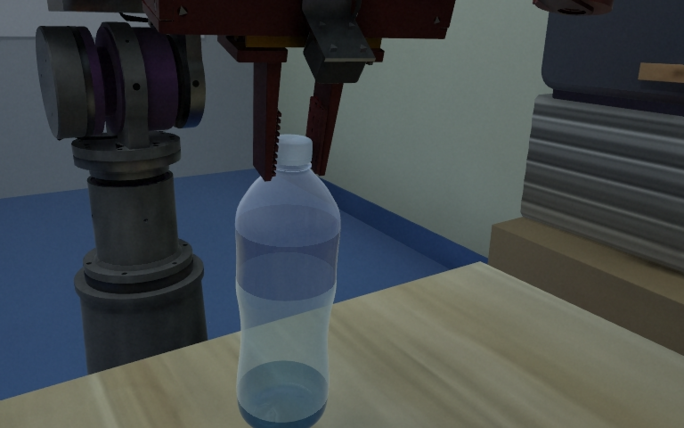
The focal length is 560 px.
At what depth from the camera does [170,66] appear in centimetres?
63.3

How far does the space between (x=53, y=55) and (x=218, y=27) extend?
39.6cm

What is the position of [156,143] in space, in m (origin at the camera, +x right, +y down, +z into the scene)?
(-0.217, -0.083, 0.657)

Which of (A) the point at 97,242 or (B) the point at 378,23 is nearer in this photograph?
(B) the point at 378,23

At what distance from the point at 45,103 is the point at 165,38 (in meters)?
0.16

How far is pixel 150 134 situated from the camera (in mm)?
721

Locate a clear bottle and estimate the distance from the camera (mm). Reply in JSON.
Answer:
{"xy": [297, 278], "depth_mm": 341}

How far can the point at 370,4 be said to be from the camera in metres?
0.29

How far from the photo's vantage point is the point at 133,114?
62.4 centimetres

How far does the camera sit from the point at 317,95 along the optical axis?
337 mm

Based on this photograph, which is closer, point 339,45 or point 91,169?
point 339,45

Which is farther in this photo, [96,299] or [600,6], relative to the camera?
[96,299]

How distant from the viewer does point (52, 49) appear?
573 millimetres

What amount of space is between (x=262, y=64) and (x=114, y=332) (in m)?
0.50

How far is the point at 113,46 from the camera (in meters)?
0.61

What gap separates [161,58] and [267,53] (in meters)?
0.39

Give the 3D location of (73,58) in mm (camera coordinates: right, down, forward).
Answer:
(-277, -161, 580)

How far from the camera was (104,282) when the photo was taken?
2.217 ft
